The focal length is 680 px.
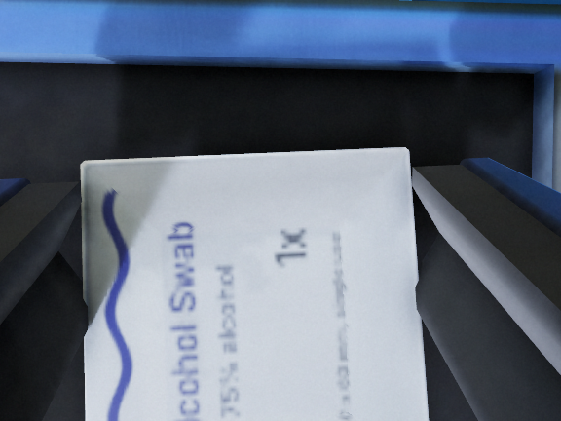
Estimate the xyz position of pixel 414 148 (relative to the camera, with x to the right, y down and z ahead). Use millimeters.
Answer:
(27, -13, 138)

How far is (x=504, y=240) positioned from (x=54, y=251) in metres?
0.06

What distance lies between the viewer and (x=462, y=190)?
0.09 meters

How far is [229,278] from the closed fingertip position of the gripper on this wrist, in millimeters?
9

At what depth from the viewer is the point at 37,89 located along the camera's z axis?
135mm

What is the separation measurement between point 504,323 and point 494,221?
0.01 meters

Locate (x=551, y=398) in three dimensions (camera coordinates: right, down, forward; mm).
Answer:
(26, 18, 65)

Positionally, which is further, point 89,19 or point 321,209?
point 89,19

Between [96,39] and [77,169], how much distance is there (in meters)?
0.03

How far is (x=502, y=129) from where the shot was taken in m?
0.14

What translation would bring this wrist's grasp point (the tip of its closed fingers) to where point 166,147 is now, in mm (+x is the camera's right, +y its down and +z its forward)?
(-18, -16, 27)

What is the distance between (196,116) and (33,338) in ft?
0.21

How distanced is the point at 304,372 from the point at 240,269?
0.060ft

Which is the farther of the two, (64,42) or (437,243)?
(64,42)

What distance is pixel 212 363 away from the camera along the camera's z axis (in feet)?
0.34

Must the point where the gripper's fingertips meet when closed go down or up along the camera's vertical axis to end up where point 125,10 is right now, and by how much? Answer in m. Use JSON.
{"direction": "up", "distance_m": 0.041}

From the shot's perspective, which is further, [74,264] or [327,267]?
[74,264]

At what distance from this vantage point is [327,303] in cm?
10.4

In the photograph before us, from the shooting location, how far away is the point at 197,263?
0.10 m

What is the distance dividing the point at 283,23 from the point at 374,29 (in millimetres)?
17

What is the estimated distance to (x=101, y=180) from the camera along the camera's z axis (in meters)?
0.10

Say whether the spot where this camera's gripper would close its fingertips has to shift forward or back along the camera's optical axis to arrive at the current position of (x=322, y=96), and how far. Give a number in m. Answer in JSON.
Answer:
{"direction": "forward", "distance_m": 0.028}

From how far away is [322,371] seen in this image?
0.337 feet

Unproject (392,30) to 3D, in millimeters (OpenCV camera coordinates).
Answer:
(21, -34, 128)

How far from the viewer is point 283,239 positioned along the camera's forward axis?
105mm
